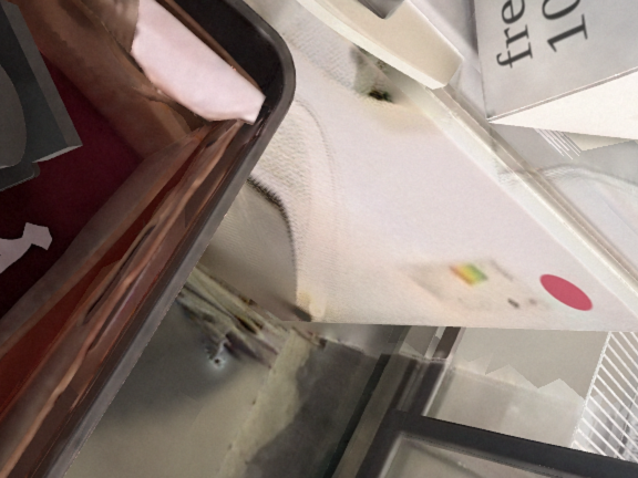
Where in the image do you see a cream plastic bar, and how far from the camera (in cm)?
[415,58], 44.8 cm

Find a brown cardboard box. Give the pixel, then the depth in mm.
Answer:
(141, 52), 403 mm

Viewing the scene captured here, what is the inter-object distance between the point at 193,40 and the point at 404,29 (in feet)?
0.471

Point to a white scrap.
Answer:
(41, 237)

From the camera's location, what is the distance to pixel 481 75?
44.9 cm

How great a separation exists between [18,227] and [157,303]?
0.210 metres

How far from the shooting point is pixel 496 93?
438 millimetres

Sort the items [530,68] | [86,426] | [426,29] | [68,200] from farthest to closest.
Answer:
[68,200]
[426,29]
[530,68]
[86,426]

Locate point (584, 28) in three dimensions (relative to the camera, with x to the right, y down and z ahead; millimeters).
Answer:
(155, -123, 377)

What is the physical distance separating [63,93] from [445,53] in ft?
1.045

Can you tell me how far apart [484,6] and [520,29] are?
1.52 inches

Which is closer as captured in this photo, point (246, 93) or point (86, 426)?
point (86, 426)

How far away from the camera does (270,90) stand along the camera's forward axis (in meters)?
0.480

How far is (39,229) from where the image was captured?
541 mm

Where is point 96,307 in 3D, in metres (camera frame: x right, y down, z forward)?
(-0.179, 0.055, 0.518)

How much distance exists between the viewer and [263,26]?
45.3 centimetres

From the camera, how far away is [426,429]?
1208 millimetres

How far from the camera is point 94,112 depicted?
55.9cm

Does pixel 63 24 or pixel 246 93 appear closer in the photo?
pixel 246 93

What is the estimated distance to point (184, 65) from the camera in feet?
1.358
